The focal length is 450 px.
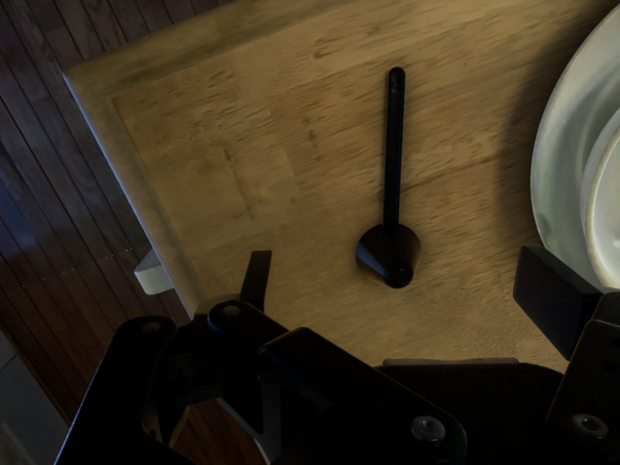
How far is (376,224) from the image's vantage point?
240 mm

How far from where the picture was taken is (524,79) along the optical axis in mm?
215

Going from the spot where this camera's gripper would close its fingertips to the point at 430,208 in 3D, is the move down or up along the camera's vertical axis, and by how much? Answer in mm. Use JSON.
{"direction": "up", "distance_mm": 22}

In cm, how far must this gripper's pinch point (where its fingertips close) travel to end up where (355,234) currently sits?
7.2

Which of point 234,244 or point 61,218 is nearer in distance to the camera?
point 234,244

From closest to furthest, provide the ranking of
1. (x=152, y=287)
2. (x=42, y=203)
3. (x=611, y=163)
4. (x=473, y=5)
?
1. (x=473, y=5)
2. (x=611, y=163)
3. (x=152, y=287)
4. (x=42, y=203)

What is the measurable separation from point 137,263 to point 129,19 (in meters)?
0.614

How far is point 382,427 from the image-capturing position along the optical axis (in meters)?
0.070

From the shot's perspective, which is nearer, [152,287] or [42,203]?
[152,287]

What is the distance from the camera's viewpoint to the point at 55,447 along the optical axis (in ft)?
4.420

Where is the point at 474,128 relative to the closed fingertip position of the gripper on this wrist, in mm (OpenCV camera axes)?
(53, -62, 53)

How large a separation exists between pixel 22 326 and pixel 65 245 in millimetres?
304

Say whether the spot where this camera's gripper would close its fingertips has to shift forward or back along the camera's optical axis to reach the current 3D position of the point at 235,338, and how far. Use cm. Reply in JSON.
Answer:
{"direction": "back", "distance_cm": 6.9}

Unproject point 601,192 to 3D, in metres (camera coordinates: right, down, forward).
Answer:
(0.148, -0.021, 0.227)

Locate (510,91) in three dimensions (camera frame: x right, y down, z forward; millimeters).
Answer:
(97, -68, 217)

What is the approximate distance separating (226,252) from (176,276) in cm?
3.4

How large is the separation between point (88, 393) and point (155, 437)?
1.6cm

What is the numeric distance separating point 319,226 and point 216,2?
3.134ft

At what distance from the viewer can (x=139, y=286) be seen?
1.258 metres

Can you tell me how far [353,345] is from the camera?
10.48 inches

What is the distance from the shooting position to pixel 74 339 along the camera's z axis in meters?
1.315

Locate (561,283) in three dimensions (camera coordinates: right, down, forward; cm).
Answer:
(7.3, 1.5, 12.9)

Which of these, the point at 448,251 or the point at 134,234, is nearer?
the point at 448,251

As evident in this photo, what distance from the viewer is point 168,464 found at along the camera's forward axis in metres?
0.069

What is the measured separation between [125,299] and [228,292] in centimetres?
113.8

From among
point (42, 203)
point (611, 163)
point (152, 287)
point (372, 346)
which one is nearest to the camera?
point (611, 163)

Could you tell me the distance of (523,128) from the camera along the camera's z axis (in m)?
0.223
